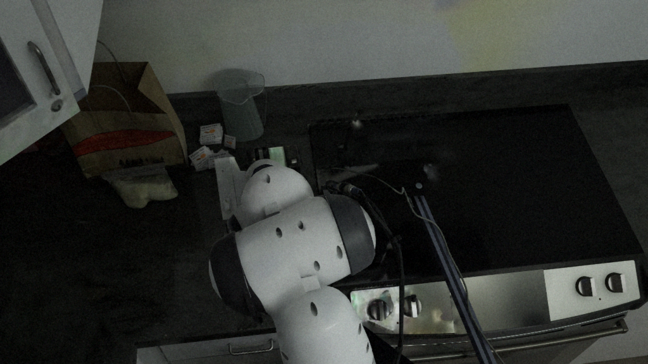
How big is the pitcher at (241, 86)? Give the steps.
Real size ~ 13.2 cm
Opposite edges: (212, 82), (262, 90)
Size in the image = sqrt((262 - 212)**2 + (90 - 82)**2) = 51 px
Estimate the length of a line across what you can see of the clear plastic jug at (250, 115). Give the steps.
Real size ~ 11.5 cm
Opposite edges: (224, 121), (266, 112)
Size in the image = sqrt((266 - 224)**2 + (121 - 112)**2) = 43 px
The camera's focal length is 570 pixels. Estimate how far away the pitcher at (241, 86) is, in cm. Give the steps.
Depth = focal length * real size / size in the image = 570 * 13.2 / 51 = 147.5 cm
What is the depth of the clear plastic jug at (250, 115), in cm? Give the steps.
Depth = focal length * real size / size in the image = 570 * 11.5 / 43 = 152.4 cm
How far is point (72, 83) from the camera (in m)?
1.02
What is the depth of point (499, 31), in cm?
154.0
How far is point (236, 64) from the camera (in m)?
1.51
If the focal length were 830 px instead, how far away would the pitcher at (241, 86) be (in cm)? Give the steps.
Depth = focal length * real size / size in the image = 830 * 13.2 / 51 = 214.8 cm
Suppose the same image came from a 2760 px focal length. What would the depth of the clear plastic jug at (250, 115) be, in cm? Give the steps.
Depth = focal length * real size / size in the image = 2760 * 11.5 / 43 = 738.1 cm
